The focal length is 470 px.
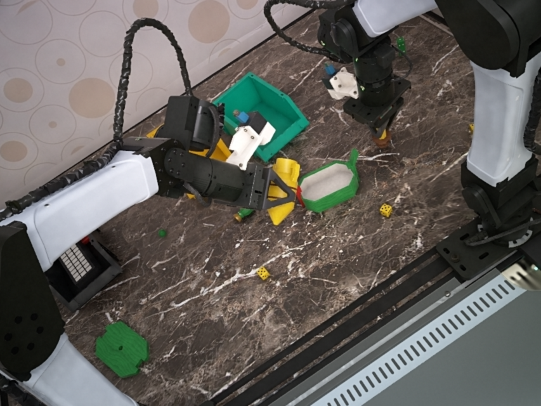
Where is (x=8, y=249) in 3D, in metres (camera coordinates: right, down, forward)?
(-0.213, 0.038, 0.385)

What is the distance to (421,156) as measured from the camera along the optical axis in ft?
2.789

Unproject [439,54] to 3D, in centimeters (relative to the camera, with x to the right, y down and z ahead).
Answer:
(34.6, -30.4, 97.0)

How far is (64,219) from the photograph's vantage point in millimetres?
454

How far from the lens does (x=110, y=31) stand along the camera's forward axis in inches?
41.52

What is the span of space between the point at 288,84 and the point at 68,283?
0.634 meters

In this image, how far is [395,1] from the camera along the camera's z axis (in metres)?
0.534

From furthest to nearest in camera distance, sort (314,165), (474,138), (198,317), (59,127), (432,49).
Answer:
(59,127) → (432,49) → (314,165) → (198,317) → (474,138)

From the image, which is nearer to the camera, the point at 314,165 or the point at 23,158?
the point at 314,165

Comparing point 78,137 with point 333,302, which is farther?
point 78,137

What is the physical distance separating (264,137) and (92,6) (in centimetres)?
56.2

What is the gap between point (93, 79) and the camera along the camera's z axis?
110.4 cm

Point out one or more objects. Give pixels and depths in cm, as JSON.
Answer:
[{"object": "green box", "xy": [337, 174], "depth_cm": 88.4}, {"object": "board", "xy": [122, 364], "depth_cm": 80.9}]

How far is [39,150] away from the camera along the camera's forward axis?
1.147 metres

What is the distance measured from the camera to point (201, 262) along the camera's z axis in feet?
2.893

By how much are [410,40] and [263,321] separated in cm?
67.2

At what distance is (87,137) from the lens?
118.5 centimetres

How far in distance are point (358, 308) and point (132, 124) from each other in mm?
784
